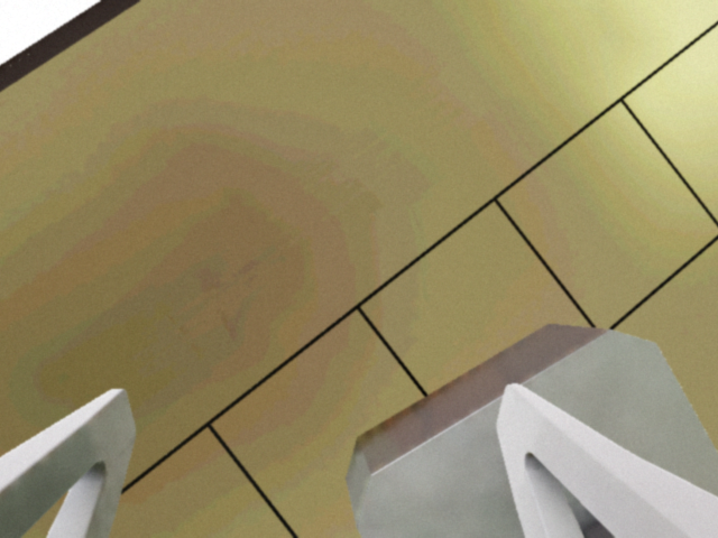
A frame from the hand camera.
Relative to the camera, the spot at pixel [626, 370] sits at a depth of 82.0 centimetres.
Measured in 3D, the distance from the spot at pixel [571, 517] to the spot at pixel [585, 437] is 2.3 centimetres.
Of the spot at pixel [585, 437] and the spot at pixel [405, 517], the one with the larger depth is the spot at pixel [405, 517].
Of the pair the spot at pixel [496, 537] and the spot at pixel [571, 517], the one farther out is the spot at pixel [496, 537].
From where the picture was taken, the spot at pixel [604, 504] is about 7.3 centimetres away.
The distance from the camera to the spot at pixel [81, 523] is 8.5 centimetres.
